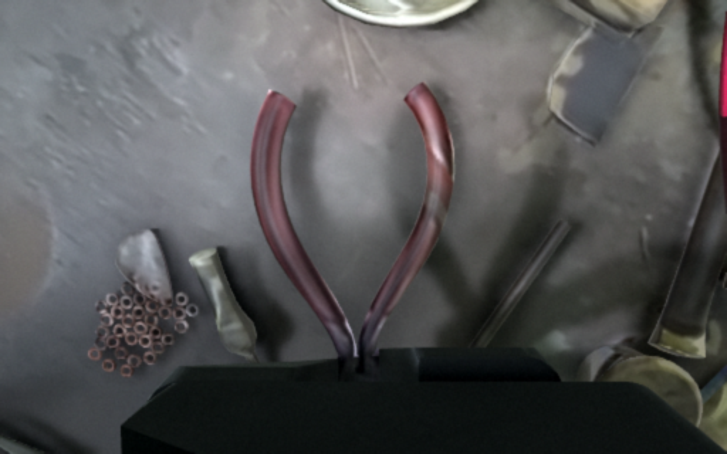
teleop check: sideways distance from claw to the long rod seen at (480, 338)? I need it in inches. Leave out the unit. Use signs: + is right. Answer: +1.6
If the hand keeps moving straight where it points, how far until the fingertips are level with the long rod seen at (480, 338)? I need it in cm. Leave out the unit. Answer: 2.1
